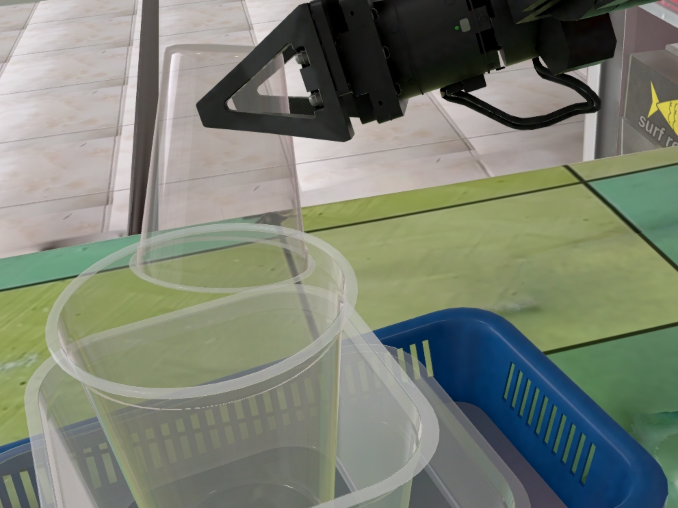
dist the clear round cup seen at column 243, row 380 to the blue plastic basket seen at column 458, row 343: 8.2 inches
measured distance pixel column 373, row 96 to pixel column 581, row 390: 6.7 inches
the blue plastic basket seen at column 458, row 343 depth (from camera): 18.1 inches
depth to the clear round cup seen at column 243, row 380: 10.8 inches
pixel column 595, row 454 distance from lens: 15.0 inches
